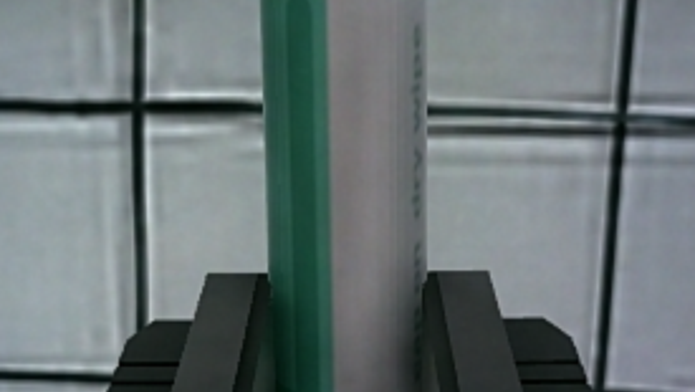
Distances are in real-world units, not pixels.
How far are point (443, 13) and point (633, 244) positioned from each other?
0.048 metres

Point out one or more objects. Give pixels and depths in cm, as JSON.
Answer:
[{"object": "white marker", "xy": [337, 251], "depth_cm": 14.3}]

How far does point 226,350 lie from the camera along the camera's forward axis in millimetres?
135

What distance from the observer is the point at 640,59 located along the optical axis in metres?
0.241

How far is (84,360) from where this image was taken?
256 millimetres

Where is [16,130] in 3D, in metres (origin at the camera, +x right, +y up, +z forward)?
(-0.052, 0.010, 0.244)

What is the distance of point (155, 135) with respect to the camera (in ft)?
0.802

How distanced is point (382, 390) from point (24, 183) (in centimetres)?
11.5

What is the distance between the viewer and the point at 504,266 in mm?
251

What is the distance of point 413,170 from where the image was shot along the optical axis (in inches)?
5.68

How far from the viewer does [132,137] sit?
9.63 inches

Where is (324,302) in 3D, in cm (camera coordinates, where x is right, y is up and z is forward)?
(-0.2, -1.0, 14.5)

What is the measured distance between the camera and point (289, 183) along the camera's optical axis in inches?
5.64
